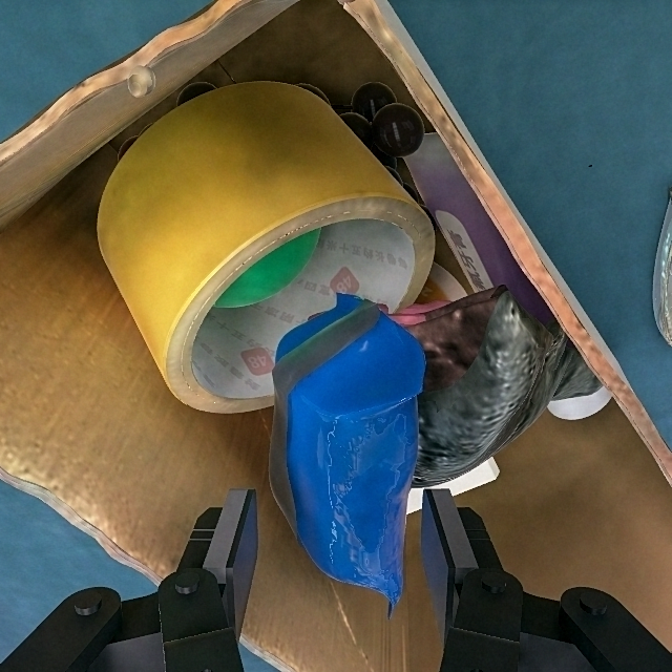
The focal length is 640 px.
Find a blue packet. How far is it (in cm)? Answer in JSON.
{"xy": [368, 370], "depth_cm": 16.8}
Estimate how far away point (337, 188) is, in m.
0.155
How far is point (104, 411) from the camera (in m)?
0.190
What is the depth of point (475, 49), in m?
0.242
